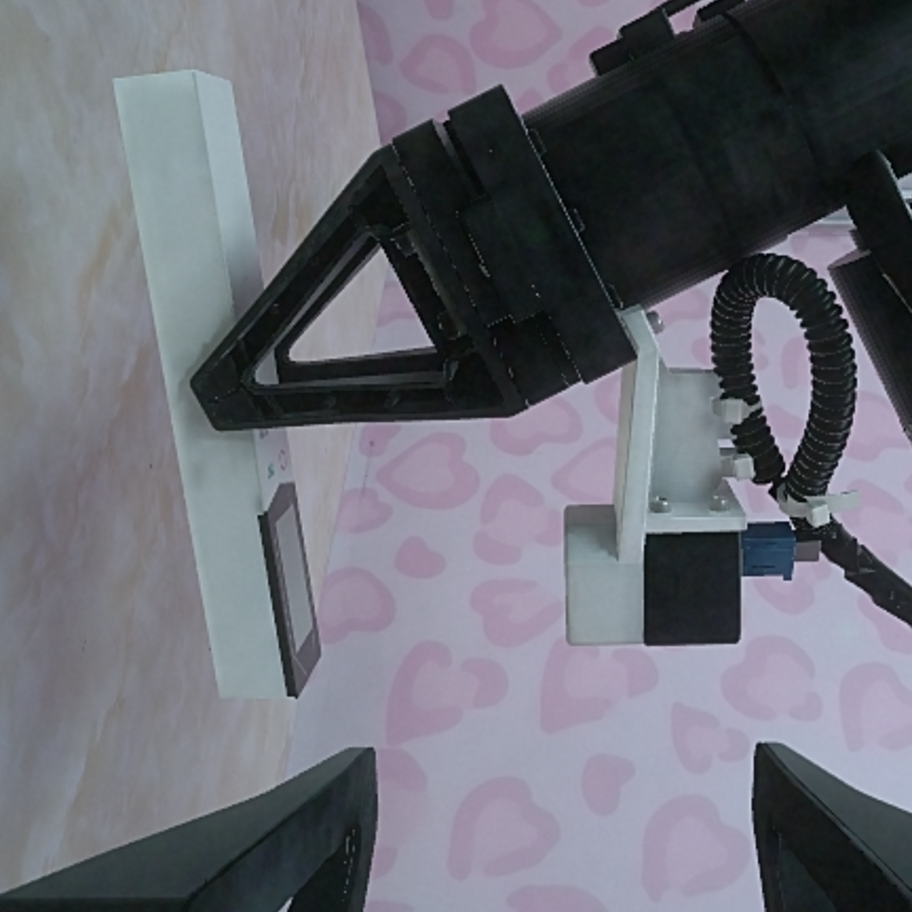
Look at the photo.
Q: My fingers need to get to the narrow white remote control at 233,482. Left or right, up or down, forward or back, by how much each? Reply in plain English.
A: 3.3 inches left, 0.6 inches up and 4.2 inches forward to reach the narrow white remote control at 233,482.
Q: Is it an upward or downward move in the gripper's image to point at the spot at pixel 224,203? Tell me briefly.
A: Go up to aim at the spot at pixel 224,203.
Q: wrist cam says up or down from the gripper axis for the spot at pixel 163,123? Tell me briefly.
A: Up, in the camera frame.
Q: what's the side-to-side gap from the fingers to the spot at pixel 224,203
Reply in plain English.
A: 3.4 inches left to line up with the spot at pixel 224,203.
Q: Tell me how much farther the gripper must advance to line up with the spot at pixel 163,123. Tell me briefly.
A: Approx. 4.4 inches.
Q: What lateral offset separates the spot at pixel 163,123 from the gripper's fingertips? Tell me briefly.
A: Something like 3.8 inches left.
